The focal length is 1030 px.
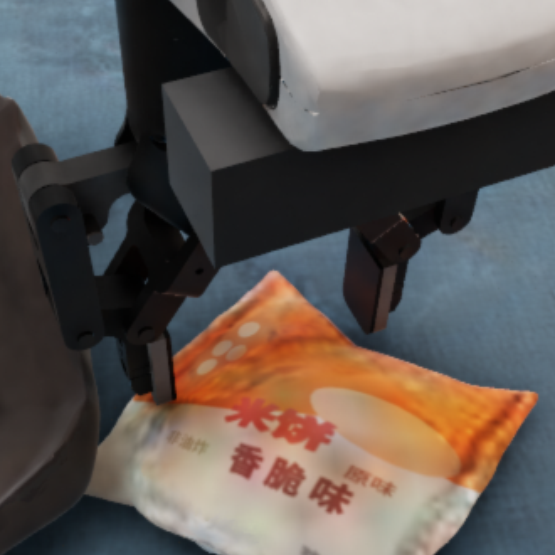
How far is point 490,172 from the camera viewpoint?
0.684 feet

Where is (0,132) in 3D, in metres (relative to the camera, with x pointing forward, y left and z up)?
(0.397, 0.105, 0.055)

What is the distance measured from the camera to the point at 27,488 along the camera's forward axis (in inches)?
11.75

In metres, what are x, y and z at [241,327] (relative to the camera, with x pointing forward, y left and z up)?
(0.369, 0.013, -0.018)

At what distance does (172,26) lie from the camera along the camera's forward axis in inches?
8.80

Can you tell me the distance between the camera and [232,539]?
307mm

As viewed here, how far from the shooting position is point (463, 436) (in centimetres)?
33.6

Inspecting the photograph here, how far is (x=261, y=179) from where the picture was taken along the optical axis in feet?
0.599

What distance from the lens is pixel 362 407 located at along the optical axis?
0.329 metres

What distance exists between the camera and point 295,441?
1.032 ft

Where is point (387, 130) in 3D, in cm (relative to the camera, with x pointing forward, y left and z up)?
(17.3, -1.8, 2.4)

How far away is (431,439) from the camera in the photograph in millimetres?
331
